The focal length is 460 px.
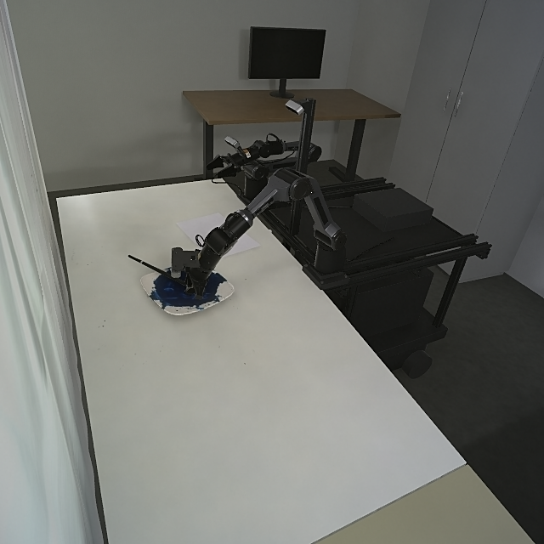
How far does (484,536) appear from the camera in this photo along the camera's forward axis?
88.7 centimetres

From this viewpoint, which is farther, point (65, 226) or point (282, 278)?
point (65, 226)

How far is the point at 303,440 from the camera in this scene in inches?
40.56

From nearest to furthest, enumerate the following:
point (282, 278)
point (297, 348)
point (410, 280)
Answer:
point (297, 348) → point (282, 278) → point (410, 280)

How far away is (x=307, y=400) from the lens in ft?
3.69

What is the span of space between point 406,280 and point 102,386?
4.419 ft

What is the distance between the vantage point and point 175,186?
2062 millimetres

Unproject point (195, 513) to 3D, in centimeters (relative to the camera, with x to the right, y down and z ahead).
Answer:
(-14.7, 46.2, 87.7)

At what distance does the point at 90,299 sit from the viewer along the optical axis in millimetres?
1371

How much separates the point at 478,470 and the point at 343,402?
1088mm

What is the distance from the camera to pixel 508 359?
2.41 meters

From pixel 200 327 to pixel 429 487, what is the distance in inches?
27.61

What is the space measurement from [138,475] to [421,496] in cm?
58.0

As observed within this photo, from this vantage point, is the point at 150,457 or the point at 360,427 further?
the point at 360,427

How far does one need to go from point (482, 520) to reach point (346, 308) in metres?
0.96

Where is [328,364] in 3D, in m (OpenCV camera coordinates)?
(0.152, 0.247, 1.232)

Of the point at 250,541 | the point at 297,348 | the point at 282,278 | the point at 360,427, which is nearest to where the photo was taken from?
the point at 250,541

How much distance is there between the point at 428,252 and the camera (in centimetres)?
180.3

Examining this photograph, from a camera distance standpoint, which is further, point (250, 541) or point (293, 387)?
point (293, 387)

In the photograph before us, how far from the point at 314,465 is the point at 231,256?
832 mm

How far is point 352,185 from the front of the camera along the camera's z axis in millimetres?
2252

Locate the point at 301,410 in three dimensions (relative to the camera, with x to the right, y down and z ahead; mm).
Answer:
(70, 332, 1097)

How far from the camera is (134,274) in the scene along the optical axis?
4.889 ft
